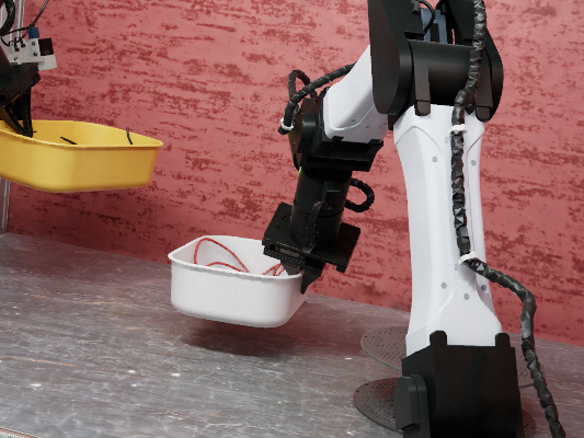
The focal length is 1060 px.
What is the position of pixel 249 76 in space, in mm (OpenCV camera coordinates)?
(-65, -218, 1615)

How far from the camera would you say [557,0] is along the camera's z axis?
1463 millimetres

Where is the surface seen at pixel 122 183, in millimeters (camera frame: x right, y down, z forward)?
(-229, -48, 1423)

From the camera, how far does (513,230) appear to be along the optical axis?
1.526m

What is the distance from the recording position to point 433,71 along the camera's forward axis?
845 millimetres

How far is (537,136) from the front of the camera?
1.497m

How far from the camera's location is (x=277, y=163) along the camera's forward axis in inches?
63.85

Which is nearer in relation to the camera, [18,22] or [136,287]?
[136,287]

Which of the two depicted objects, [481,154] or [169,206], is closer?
[481,154]

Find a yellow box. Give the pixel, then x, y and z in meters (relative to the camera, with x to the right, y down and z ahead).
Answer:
[43, 165], at (-0.310, -0.066, 1.315)

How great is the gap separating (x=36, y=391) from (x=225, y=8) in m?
0.754

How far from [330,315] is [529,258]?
0.985 ft

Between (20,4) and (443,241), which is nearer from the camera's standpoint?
(443,241)

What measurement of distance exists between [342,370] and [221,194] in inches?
19.29

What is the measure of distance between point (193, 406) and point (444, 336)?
38.5cm

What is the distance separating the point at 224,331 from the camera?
1353 millimetres

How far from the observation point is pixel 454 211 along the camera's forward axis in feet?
2.640

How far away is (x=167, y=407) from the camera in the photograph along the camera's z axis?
1.066 metres
